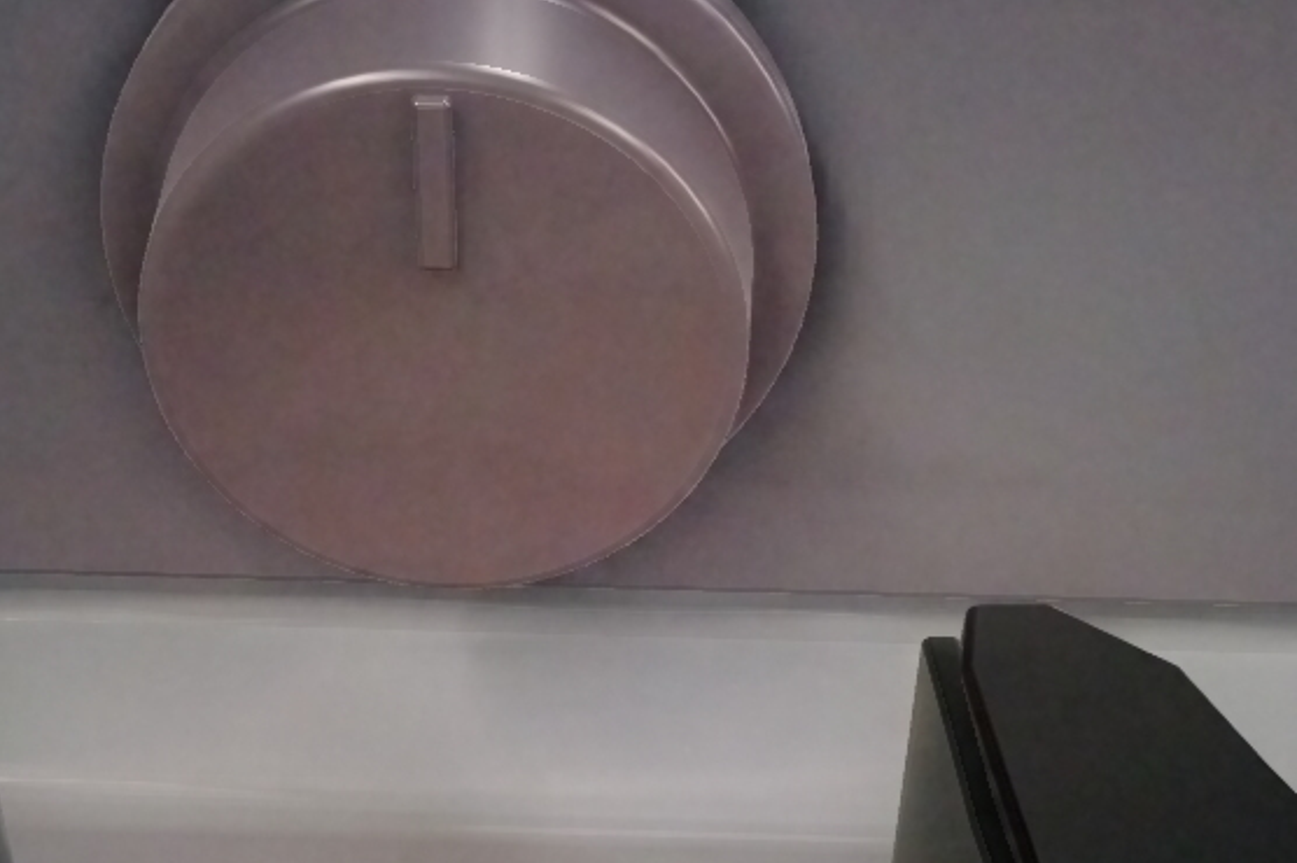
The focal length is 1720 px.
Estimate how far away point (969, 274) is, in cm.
12.5
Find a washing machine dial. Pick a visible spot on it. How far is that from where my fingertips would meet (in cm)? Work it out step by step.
Where the fingertips would meet: pixel (459, 668), depth ≈ 9.6 cm
Washing machine dial: pixel (411, 206), depth ≈ 10.2 cm
Ahead = object depth − fingertip depth = 10.2 − 9.6 = 0.6 cm
Right of the fingertips ≈ -0.3 cm
Down from the fingertips ≈ -2.7 cm
Total distance = √(ahead² + right² + down²) = √(0.6² + (-0.3)² + (-2.7)²) = 2.8 cm
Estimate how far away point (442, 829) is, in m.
0.142
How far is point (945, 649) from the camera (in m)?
0.085
